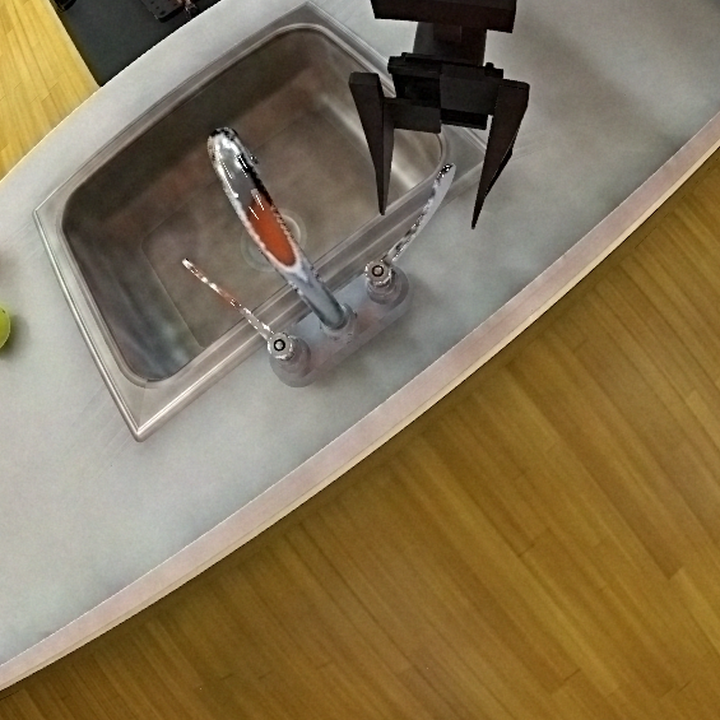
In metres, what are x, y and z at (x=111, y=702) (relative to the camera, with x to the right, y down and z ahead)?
(-0.820, 1.177, 1.264)

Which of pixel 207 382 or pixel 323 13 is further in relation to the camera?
pixel 323 13

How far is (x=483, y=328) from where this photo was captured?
13.68 inches

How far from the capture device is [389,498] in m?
1.271

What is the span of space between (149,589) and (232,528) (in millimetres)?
96

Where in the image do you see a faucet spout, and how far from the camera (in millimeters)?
(261,210), 240 millimeters

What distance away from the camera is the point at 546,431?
1242mm

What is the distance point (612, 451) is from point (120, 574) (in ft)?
3.905

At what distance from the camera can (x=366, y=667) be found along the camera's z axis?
1201 mm

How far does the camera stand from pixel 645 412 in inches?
47.56

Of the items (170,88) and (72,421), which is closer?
(72,421)

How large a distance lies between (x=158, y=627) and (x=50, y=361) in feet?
3.796

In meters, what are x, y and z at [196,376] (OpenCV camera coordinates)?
(-0.161, 0.018, 0.476)

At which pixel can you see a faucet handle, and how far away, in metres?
(279,345), 0.402 metres

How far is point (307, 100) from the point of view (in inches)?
25.18

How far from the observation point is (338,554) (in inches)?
49.77

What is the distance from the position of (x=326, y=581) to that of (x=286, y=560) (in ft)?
0.410

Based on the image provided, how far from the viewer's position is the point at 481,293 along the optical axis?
455 millimetres
